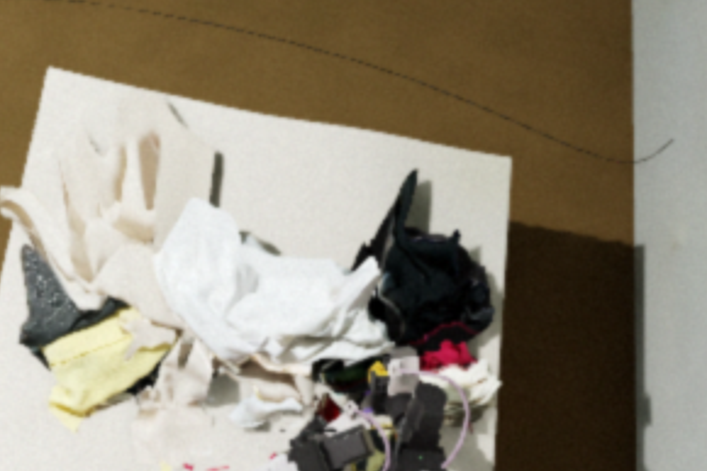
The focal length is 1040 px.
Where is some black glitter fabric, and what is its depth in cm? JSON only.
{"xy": [42, 325], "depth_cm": 184.6}
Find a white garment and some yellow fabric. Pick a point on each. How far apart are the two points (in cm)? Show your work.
White garment: at (318, 313), depth ≈ 181.7 cm
Yellow fabric: at (96, 364), depth ≈ 186.4 cm
Difference across the image ≈ 40.7 cm
Depth difference = 186.4 - 181.7 = 4.7 cm
Distance = √(difference across the image² + depth difference²) = √(40.7² + 4.7²) = 41.0 cm
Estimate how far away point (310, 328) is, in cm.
181.2
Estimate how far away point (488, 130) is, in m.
3.03
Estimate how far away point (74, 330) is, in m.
1.85
